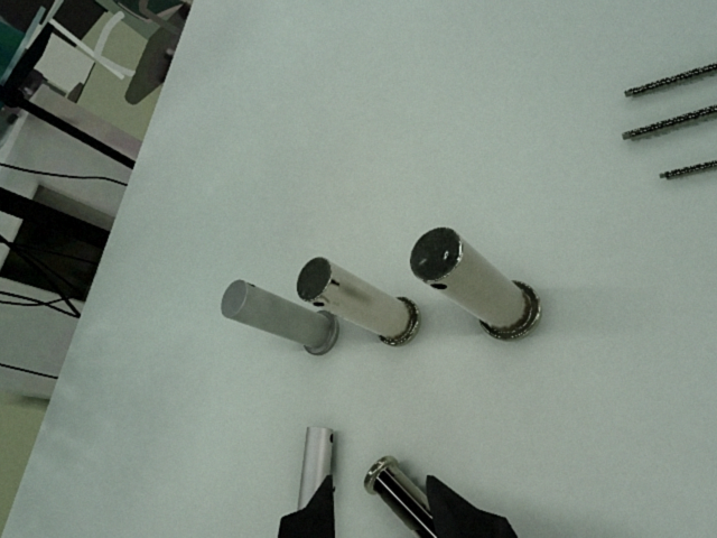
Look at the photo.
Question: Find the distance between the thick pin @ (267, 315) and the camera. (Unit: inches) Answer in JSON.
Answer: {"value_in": 8.5}

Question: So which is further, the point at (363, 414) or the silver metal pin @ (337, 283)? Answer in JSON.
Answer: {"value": "point at (363, 414)"}

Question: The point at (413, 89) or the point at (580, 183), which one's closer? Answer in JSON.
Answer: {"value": "point at (580, 183)"}

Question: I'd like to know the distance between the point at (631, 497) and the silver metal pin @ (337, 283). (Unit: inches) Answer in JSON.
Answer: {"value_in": 4.8}

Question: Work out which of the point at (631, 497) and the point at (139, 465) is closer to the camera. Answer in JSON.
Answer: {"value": "point at (631, 497)"}

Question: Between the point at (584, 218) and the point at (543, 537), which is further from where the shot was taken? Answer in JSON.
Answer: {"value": "point at (584, 218)"}

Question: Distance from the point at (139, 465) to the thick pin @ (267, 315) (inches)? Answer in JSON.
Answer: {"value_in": 8.1}

